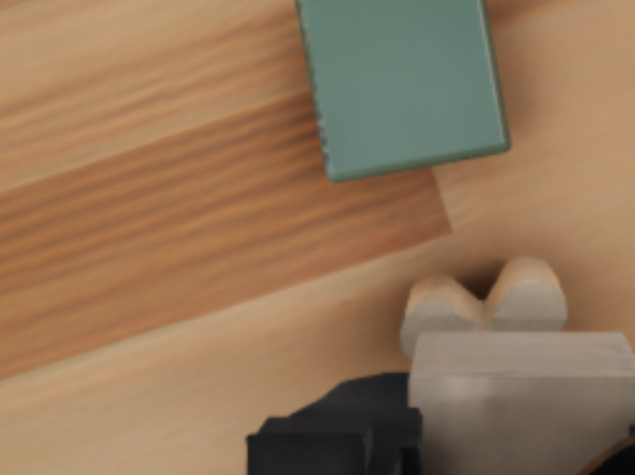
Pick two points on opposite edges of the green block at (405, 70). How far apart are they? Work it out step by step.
Physical size ~ 2.8 cm
Edge pixels: (310, 88), (494, 55)
Apparent size = sqrt((494 - 310)**2 + (88 - 55)**2) = 187 px
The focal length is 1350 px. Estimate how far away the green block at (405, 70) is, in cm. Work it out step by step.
Depth = focal length * physical size / apparent size = 1350 * 2.8 / 187 = 20.2 cm
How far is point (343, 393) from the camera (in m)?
0.172
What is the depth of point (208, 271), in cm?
23.4
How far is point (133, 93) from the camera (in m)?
0.233
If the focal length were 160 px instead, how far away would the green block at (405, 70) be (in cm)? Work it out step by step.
Depth = focal length * physical size / apparent size = 160 * 2.8 / 187 = 2.4 cm
